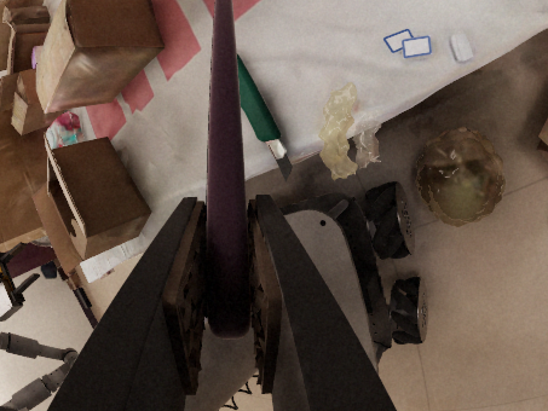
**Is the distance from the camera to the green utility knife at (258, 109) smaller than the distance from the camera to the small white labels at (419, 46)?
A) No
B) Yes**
A) No

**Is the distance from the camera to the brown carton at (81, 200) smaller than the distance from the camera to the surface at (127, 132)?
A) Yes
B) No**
A) Yes

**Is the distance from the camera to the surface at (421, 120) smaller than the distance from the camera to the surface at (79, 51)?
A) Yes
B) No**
B) No

